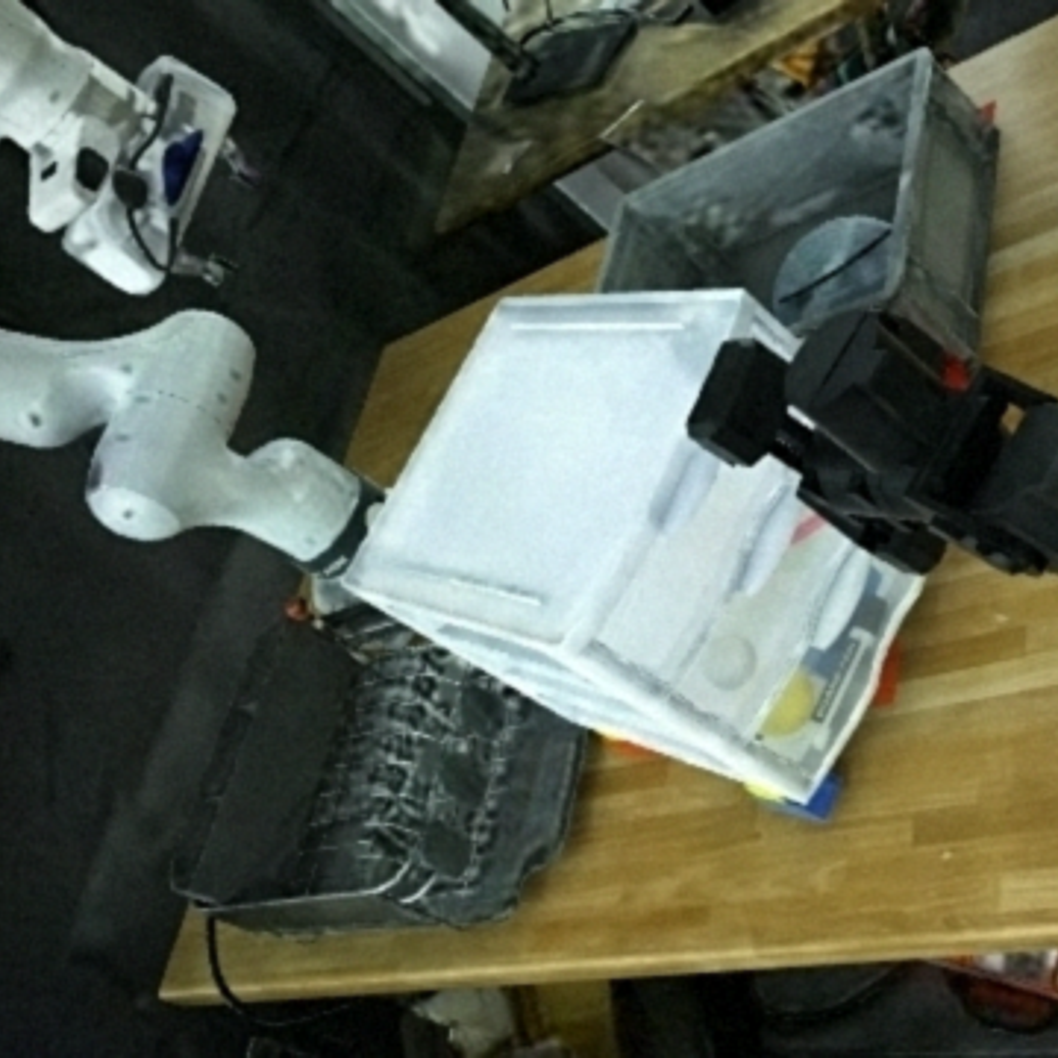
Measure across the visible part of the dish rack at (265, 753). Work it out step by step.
True span ~ 11.3 cm
Opposite edges: (215, 746), (323, 782)
Span in pixels = sqrt((323 - 215)**2 + (782 - 746)**2) = 114 px
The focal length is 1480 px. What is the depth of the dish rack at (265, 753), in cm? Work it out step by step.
Depth = focal length * true span / span in pixels = 1480 * 11.3 / 114 = 146.7 cm
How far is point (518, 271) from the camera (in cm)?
247.8
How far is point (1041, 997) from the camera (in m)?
1.606
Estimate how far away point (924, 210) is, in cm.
126.8
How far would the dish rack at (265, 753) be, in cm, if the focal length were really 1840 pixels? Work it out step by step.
Depth = focal length * true span / span in pixels = 1840 * 11.3 / 114 = 182.4 cm
